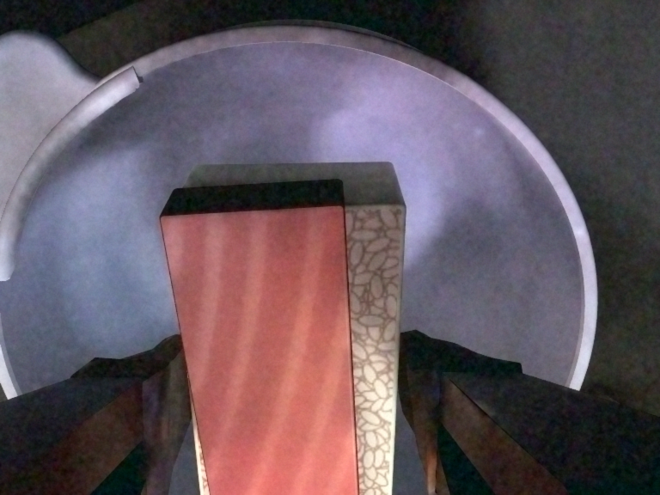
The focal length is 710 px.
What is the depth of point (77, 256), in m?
0.167
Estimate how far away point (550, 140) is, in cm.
17.7
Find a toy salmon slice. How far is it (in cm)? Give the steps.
Pixel: (269, 430)
Edges: (182, 345), (351, 336)
Size in pixels = sqrt((351 - 182)**2 + (345 - 336)**2) = 169 px
Physical size ~ 2.5 cm
Depth = focal length * physical size / size in pixels = 710 * 2.5 / 169 = 10.5 cm
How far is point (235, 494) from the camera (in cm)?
11.5
